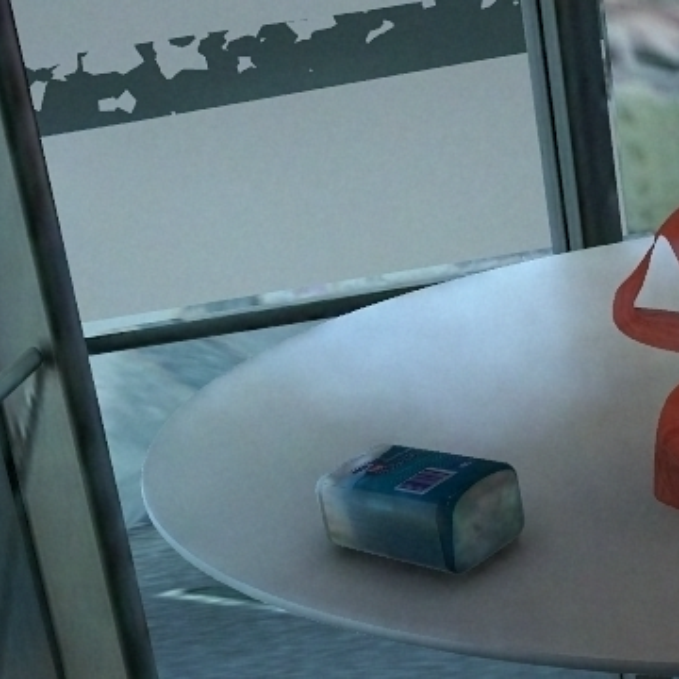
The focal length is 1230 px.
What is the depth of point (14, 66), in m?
1.82
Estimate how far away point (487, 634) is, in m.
0.52
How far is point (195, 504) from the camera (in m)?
0.75
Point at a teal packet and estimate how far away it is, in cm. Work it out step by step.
Position in the image: (449, 513)
Endpoints: (317, 490), (524, 525)
Size in pixels = √((524 − 317)² + (525 − 490)²) = 210 px
True size ≈ 10.6 cm
Depth = focal length × true size / size in pixels = 1230 × 10.6 / 210 = 62.1 cm
